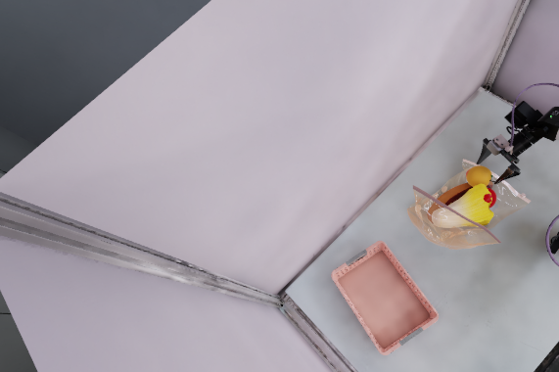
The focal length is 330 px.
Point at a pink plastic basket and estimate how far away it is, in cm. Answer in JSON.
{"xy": [373, 293], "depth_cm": 110.8}
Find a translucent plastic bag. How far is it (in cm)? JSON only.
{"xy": [464, 231], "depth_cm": 83.7}
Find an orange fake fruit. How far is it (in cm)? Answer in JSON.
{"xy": [476, 177], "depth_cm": 108.9}
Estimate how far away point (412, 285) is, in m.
1.046
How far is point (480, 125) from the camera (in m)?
1.250
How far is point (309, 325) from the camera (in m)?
1.132
